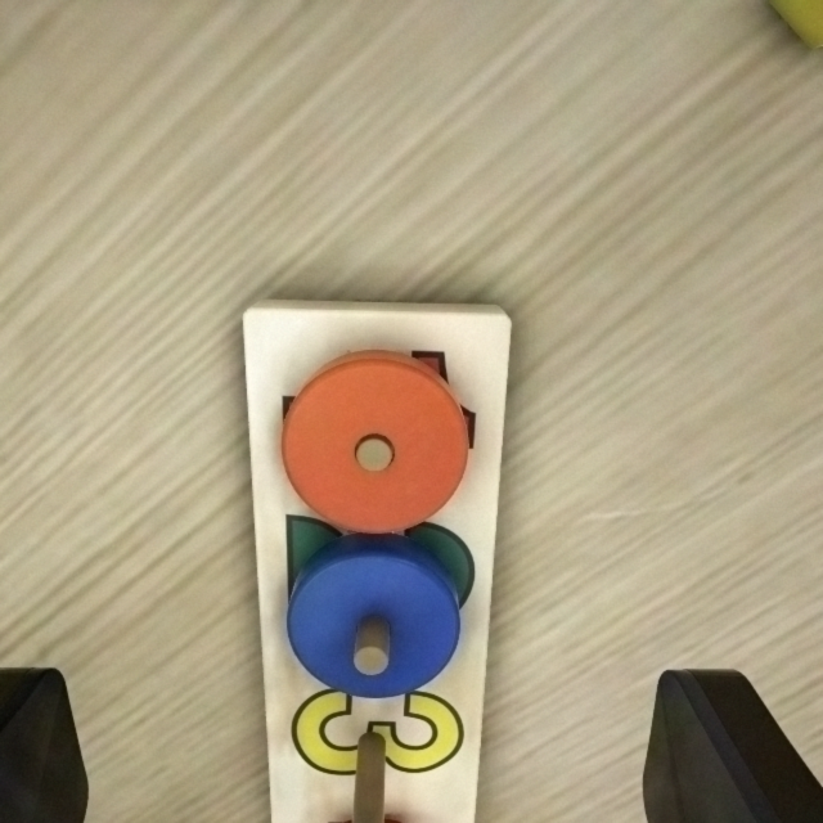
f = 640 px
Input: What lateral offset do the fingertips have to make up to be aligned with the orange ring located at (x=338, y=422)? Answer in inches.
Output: left 0.3
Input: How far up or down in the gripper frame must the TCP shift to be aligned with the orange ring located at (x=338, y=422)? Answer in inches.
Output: up 0.5
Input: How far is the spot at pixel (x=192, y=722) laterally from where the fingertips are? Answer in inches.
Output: left 2.1
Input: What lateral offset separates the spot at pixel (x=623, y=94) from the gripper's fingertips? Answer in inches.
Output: right 1.8
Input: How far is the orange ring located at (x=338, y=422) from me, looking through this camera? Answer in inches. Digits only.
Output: 4.8
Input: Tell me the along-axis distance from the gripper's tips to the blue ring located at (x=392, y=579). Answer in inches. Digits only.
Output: 2.1
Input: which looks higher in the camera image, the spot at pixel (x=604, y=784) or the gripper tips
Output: the gripper tips
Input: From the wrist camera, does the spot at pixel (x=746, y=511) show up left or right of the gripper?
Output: right
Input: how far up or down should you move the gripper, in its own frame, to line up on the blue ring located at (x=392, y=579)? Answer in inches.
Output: down 0.8
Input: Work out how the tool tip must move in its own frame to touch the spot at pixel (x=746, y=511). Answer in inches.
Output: right 3.4, down 0.7, forward 3.0
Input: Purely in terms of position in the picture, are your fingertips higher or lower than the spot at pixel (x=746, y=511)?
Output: lower
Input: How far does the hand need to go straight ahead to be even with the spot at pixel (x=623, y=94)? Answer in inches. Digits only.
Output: 3.1
